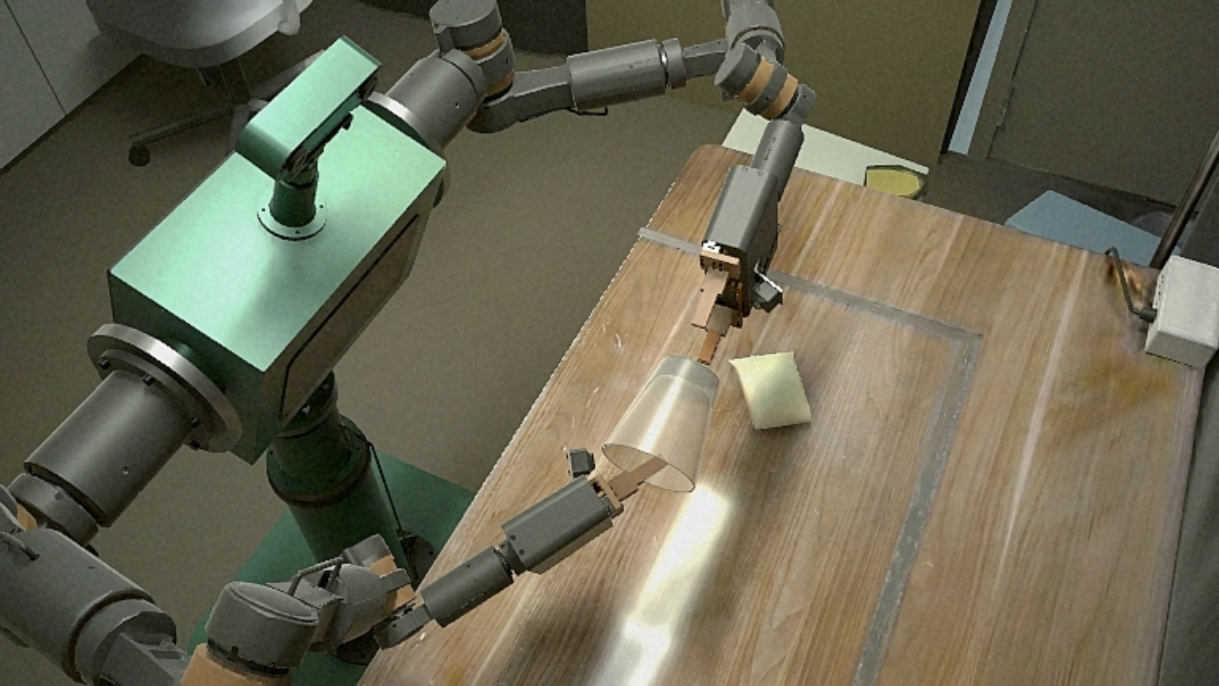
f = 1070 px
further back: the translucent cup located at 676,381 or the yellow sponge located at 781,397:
yellow sponge
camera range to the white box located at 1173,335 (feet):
4.3
